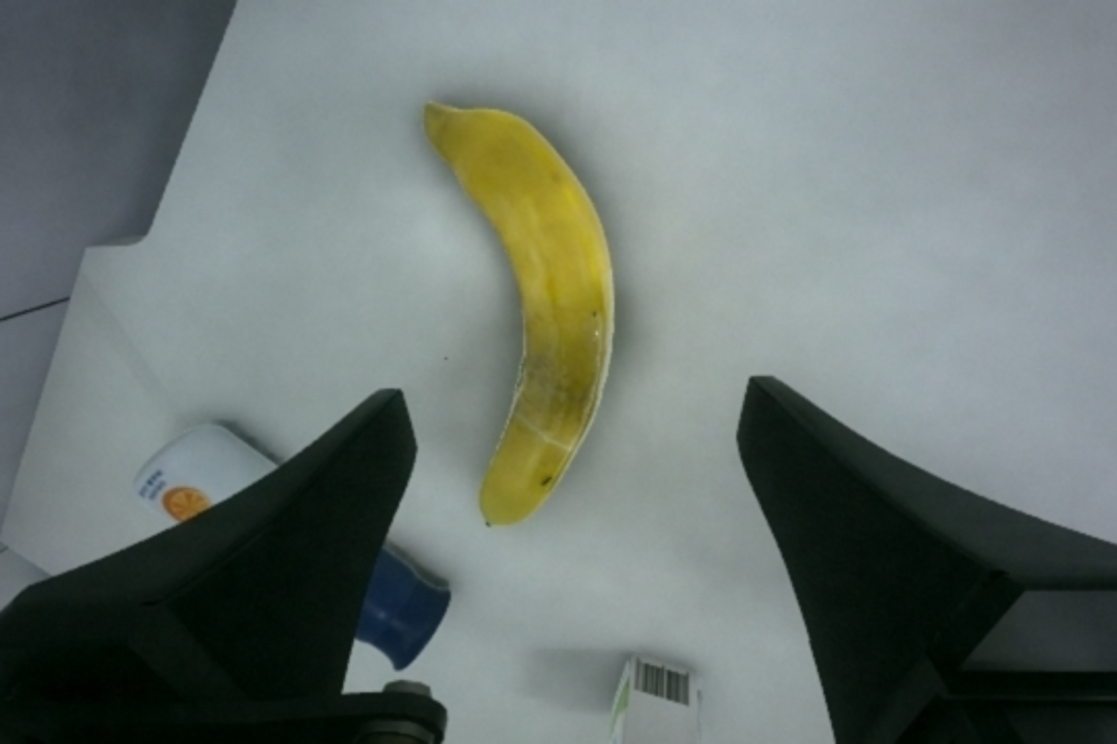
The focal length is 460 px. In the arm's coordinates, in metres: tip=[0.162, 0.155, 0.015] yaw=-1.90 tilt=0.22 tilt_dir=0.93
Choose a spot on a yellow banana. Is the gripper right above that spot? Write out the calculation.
Yellow banana: pixel (557, 346)
Going straight down, the gripper lands at: (602, 340)
Error right in the picture ~ -0.015 m
Error up in the picture ~ -0.001 m
Picture right, in the arm's axes = (cos(yaw), sin(yaw)) = (cos(-1.90), sin(-1.90)) = (-0.323, -0.946)
Picture up, in the arm's axes = (-sin(yaw), cos(yaw)) = (0.946, -0.323)
Move = error right * picture right + error up * picture up = -0.015 * (-0.323, -0.946) + (-0.001) * (0.946, -0.323) = (0.004, 0.015) m
Goal = tip + move = (0.162, 0.155) + (0.004, 0.015) = (0.166, 0.170) m
Distance to move = sqrt(0.004**2 + 0.015**2) = 0.016 m
Lined up (within 0.02 m)? 0.016 < 0.02, so yes
